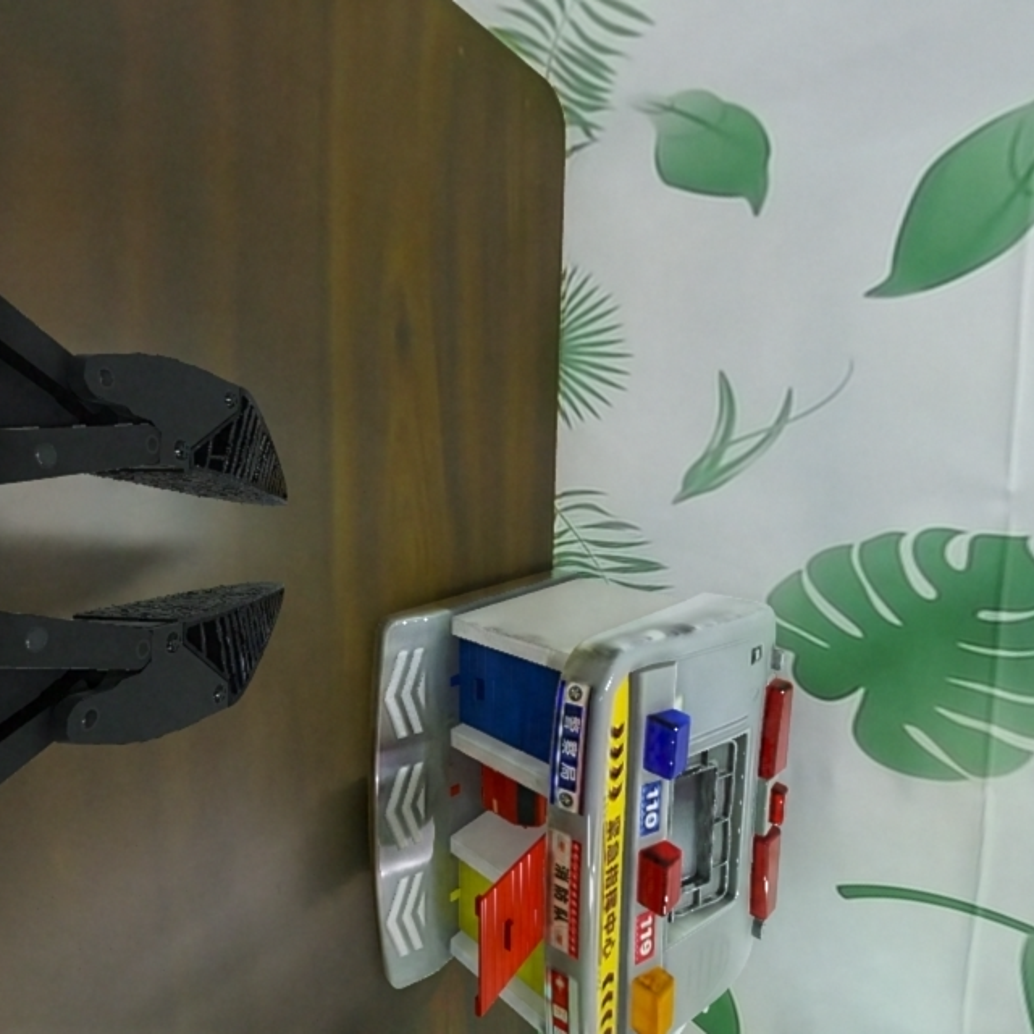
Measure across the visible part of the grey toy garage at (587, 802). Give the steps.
True size ≈ 24.6 cm
Edge pixels: (368, 792), (786, 812)
Size in the image = sqrt((786 - 368)^2 + (812 - 792)^2) = 418 px
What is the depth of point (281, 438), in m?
0.266
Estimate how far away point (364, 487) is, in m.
0.303
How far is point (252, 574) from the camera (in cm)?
26.2
